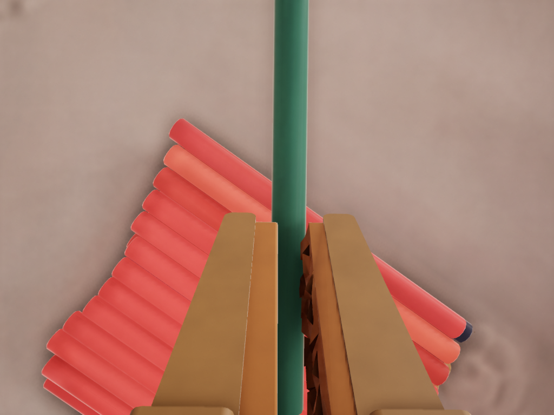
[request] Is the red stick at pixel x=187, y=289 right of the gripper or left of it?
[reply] left
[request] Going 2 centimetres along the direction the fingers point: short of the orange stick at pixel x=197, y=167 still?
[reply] yes
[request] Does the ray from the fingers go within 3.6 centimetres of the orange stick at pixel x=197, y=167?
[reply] yes
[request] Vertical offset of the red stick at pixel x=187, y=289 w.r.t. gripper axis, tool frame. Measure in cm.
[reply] 2.4 centimetres down
